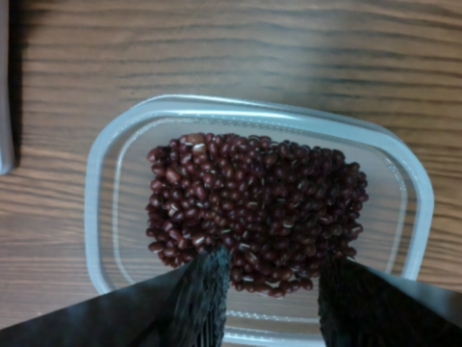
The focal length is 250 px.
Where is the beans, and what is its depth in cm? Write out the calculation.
Position in the image: (233, 146)
Edge pixels: (228, 145), (257, 139)
Size in pixels = sqrt((257 - 228)^2 + (145 - 139)^2) = 30 px
Physical size ≈ 1.7 cm
Depth = focal length * physical size / size in pixels = 250 * 1.7 / 30 = 14.2 cm
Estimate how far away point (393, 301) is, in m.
0.043
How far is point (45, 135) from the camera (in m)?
0.183
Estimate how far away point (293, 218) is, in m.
0.149
